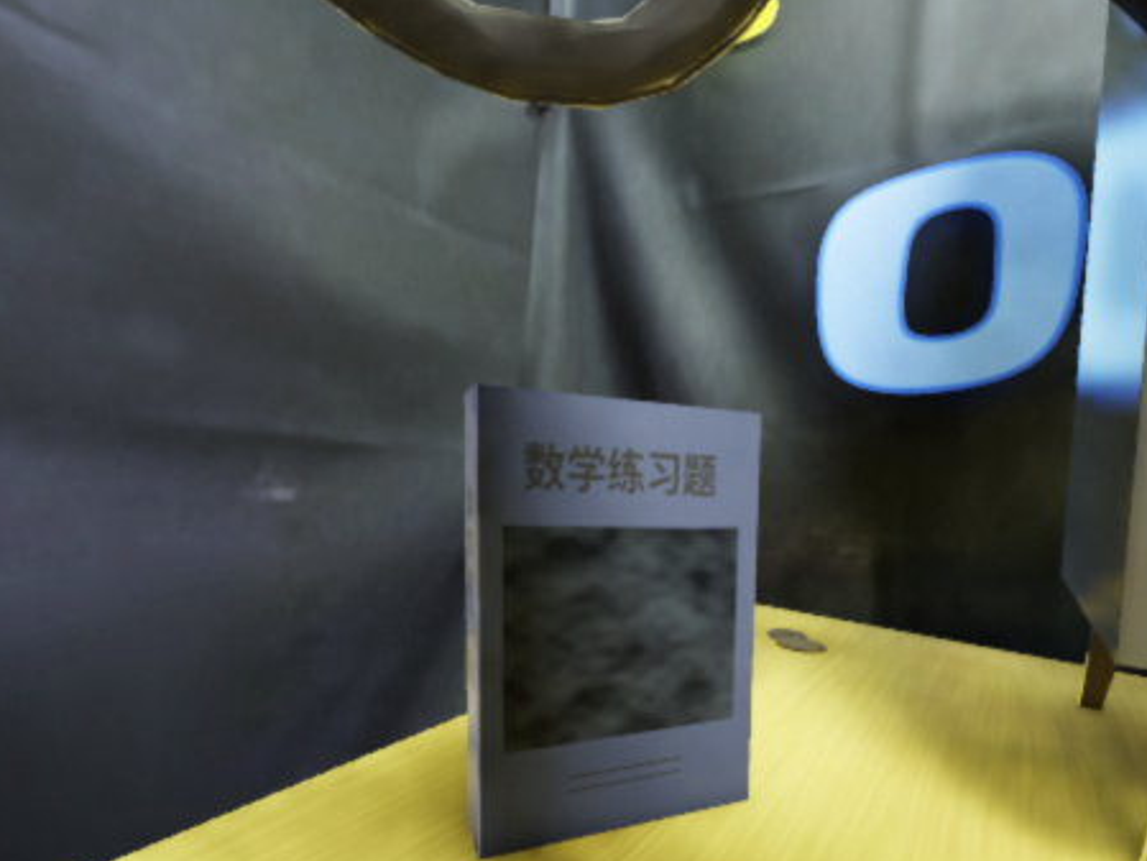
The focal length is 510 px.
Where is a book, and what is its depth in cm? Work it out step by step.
Pixel: (660, 688)
Endpoints: (613, 398), (613, 830)
Apparent size = 830 - 398 = 432 px
Actual size ≈ 24.6 cm
Depth = focal length * actual size / apparent size = 510 * 24.6 / 432 = 29.0 cm
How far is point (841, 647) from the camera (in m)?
0.624
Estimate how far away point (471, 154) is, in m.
0.889
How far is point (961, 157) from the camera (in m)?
0.681
